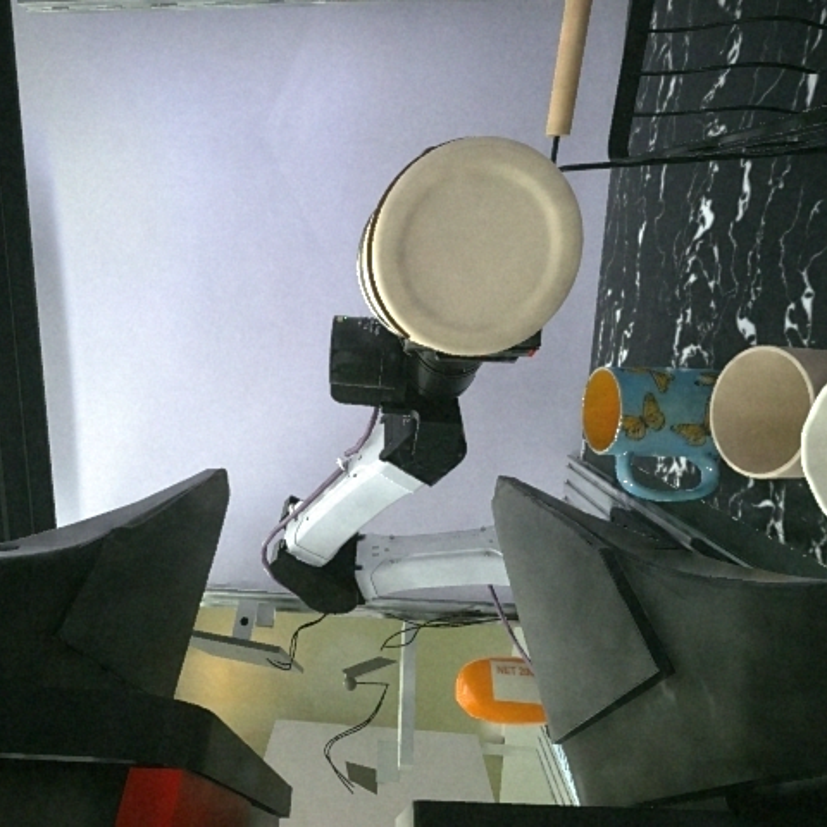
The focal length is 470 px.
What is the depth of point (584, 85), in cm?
73.0
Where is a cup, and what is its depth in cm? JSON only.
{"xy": [495, 223], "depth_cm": 14.3}
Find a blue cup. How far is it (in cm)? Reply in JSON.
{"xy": [629, 428], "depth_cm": 42.3}
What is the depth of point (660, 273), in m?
0.566
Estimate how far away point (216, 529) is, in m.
0.140
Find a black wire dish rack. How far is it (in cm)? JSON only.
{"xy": [626, 97], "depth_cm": 35.5}
